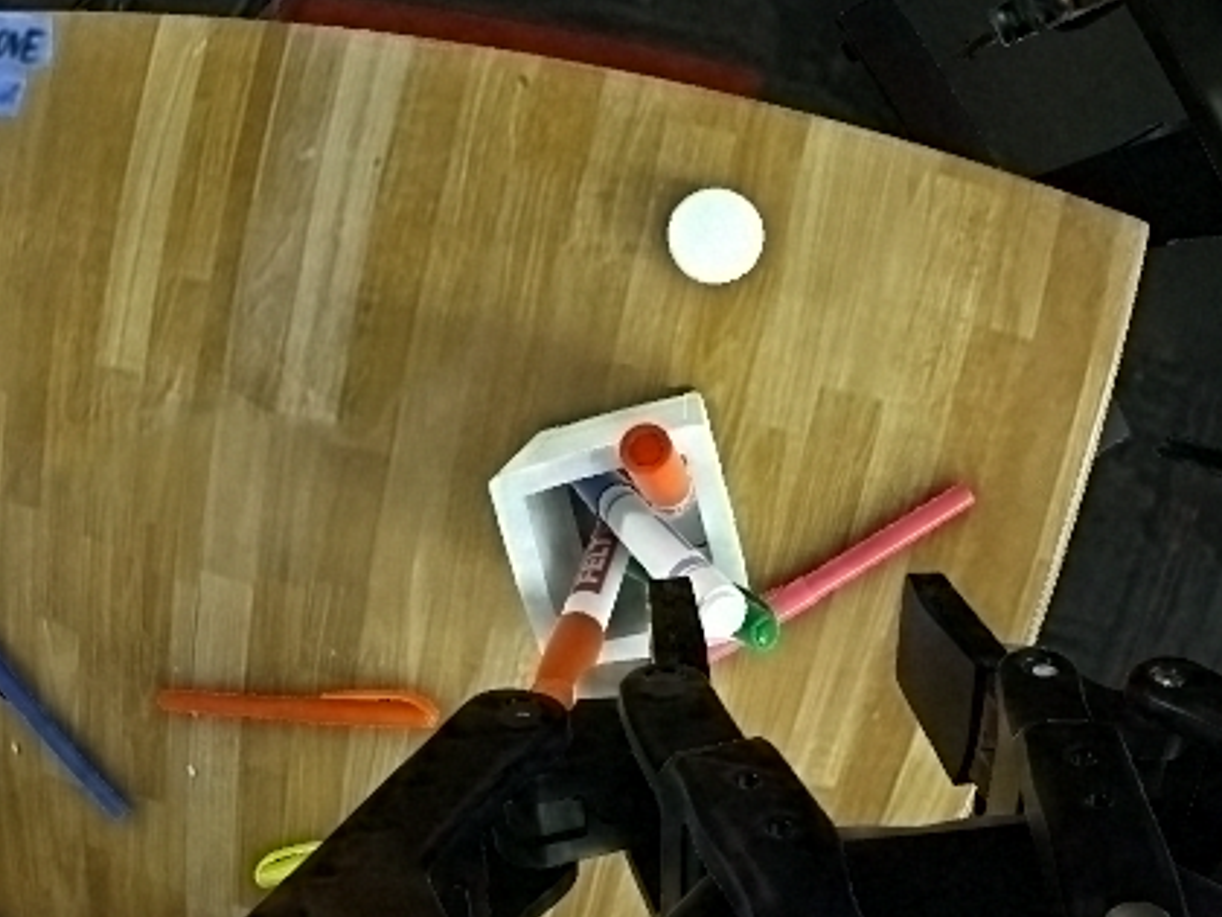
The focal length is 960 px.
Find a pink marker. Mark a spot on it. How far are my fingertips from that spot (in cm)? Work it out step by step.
Where the fingertips would meet: pixel (798, 621), depth ≈ 17.0 cm
Pink marker: pixel (853, 557), depth ≈ 37.3 cm
Forward = object depth − fingertip depth = 37.3 − 17.0 = 20.3 cm
Right of the fingertips ≈ 6.4 cm
Down from the fingertips ≈ -0.4 cm
Distance = √(forward² + right² + down²) = √(20.3² + 6.4² + (-0.4)²) = 21.3 cm
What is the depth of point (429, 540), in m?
0.395
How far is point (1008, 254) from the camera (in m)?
0.350
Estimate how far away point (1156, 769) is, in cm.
11.7
